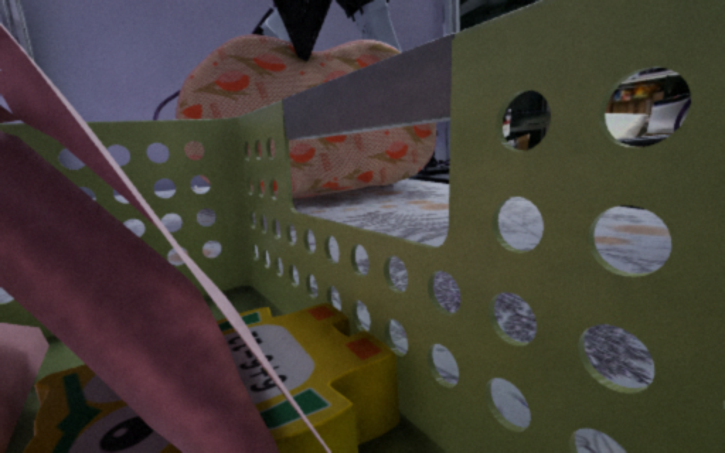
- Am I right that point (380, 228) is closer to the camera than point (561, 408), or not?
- No.
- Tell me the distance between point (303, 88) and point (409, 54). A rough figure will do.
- 0.39 m.
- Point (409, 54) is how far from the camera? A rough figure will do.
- 0.07 m.
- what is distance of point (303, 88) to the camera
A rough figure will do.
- 0.43 m.
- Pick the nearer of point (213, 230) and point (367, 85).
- Point (367, 85).
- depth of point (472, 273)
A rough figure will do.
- 0.06 m.
